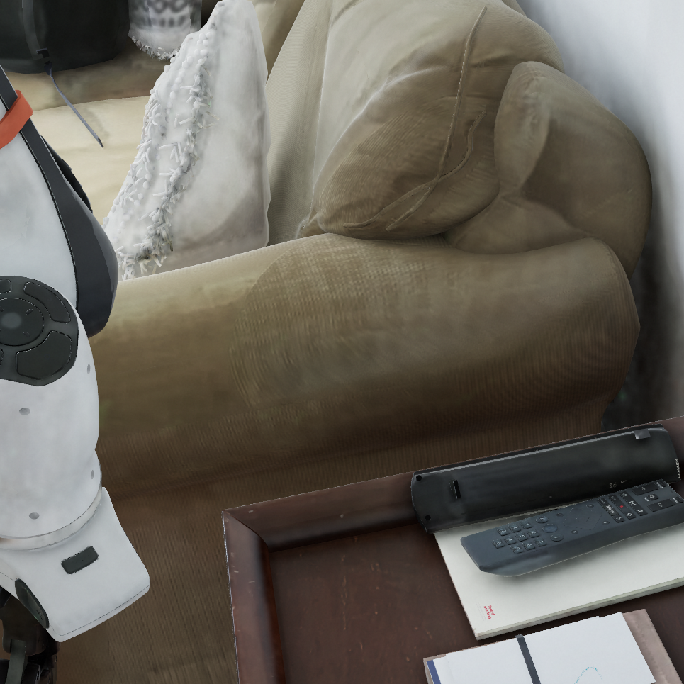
What's the depth of the point at <510, 473> in this frame (cm)? Answer in JSON.
Answer: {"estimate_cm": 112.2}
Work out how far the point at <544, 621> is from the camera's viewpoint. (in cm) Answer in JSON.
Answer: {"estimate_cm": 103.7}
What's the depth to the black remote control at <537, 550> (cm)? Answer in JSON.
Answer: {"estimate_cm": 105.4}
I want to know how far the point at <493, 477> is from the camera. (in cm) Answer in JSON.
Answer: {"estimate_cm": 112.0}
